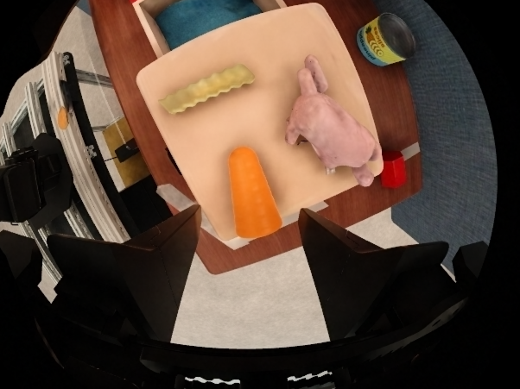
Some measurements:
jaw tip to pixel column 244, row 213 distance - 0.01 meters
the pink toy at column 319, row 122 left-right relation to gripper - right
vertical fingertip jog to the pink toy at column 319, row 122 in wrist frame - up by 0.05 meters
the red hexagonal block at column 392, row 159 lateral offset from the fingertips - right by 0.19 meters
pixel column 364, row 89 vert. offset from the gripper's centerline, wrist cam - up by 0.10 meters
